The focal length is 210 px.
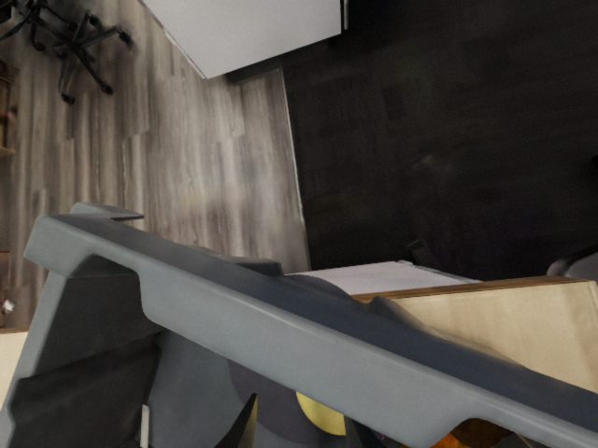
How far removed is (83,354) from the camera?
0.548ft

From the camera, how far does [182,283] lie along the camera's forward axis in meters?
0.065

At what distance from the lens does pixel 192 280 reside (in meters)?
0.065

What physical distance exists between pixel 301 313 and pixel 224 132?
1459mm

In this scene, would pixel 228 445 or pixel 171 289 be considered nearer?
pixel 171 289

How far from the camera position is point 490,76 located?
1.014 metres

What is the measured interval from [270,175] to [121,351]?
108.1 cm

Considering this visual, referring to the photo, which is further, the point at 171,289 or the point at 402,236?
the point at 402,236

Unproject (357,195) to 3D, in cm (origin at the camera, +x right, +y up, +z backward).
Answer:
(29.7, 14.5, -109.2)

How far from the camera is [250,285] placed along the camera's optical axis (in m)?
0.072

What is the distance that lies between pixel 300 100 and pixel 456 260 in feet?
3.758

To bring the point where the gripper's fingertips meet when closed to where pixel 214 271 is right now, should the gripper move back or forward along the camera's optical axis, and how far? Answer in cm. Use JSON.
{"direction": "back", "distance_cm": 4.4}

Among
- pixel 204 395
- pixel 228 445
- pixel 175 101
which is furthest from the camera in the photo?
pixel 175 101

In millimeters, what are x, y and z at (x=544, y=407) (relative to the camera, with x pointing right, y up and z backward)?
(54, -40, -47)

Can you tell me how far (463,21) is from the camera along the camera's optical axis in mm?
1068

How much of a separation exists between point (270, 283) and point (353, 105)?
1289 mm

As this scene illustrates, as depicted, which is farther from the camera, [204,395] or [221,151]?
[221,151]

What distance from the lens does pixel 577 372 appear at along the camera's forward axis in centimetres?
17.0

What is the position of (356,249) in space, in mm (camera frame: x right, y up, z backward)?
(285, -127, -1063)

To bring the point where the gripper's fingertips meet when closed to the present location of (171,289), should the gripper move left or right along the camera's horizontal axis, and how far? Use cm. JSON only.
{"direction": "left", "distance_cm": 4.0}

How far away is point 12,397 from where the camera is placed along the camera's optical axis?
0.144 m

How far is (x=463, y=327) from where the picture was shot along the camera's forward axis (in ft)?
0.625

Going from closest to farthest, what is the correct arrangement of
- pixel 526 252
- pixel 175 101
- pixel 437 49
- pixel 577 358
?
pixel 577 358 < pixel 526 252 < pixel 437 49 < pixel 175 101

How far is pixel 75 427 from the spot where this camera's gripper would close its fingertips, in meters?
0.203

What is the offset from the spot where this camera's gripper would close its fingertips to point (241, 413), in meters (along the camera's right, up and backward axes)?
(-0.028, 0.009, 0.016)

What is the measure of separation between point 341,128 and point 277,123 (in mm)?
366

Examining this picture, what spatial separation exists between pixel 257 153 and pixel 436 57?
40.99 inches
